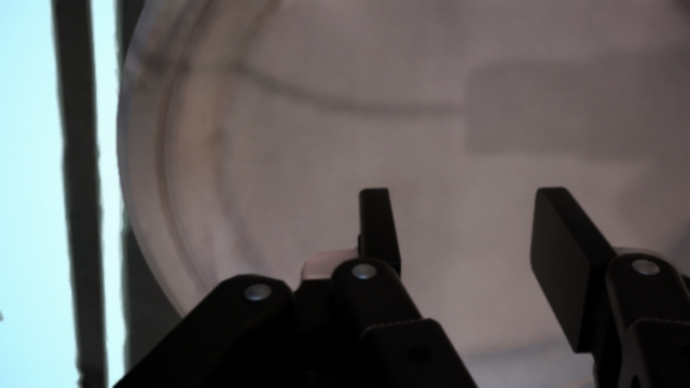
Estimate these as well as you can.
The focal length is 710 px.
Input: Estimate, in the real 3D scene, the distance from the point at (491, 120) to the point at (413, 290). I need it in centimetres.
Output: 7.3
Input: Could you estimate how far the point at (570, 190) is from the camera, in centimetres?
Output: 24.2
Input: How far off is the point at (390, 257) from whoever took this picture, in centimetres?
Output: 13.5
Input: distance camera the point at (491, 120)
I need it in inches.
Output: 9.1
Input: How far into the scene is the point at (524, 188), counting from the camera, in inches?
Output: 9.5
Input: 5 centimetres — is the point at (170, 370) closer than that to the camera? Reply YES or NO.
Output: NO
